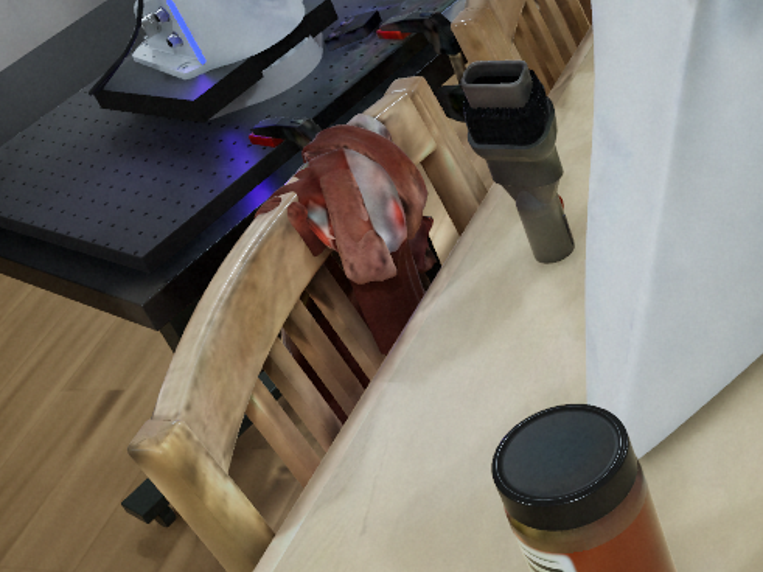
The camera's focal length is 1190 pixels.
Does the grey gadget at <507, 117> measure less than 0.087 m from side to side? Answer in JSON.
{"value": true}
Estimate the real-world distance between the grey gadget at <507, 117> and the white paper bag at <718, 95>. (in meters) Answer in JSON.
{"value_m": 0.202}
Please compare the white paper bag at <718, 95> and the grey gadget at <507, 117> and say which is nearer to the camera. Answer in JSON.
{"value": "white paper bag"}
